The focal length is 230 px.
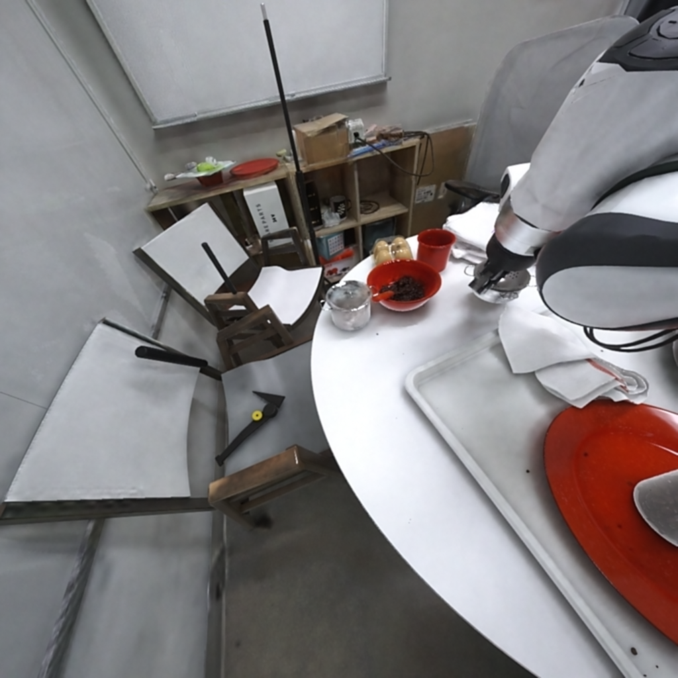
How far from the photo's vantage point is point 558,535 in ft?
0.875

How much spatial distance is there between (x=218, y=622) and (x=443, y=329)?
1.123 metres

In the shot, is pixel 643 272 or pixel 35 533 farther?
pixel 35 533

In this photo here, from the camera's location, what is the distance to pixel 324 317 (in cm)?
55.0

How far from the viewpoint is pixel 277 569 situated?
801 mm

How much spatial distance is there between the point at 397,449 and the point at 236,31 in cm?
169.5

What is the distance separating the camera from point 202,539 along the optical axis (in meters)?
0.771

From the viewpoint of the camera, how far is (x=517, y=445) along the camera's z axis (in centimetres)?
32.9

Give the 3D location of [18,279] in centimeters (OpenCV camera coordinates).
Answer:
(-69.0, -12.9, 49.1)

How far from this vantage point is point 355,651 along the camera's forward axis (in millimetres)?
669

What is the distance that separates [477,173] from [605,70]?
1.325m

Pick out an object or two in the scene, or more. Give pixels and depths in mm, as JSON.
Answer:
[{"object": "red bowl", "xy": [408, 267], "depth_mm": 567}, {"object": "red mug", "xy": [439, 251], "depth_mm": 548}, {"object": "white cloth", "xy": [576, 365], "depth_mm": 336}, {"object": "chair", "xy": [100, 465], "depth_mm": 465}]

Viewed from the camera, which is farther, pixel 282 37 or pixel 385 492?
pixel 282 37

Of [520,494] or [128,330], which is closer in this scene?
[520,494]

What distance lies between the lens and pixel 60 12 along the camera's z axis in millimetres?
839

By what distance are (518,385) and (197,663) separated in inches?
42.38

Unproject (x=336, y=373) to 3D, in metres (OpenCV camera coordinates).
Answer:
(-0.005, 0.068, 0.446)

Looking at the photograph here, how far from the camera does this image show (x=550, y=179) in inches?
8.50
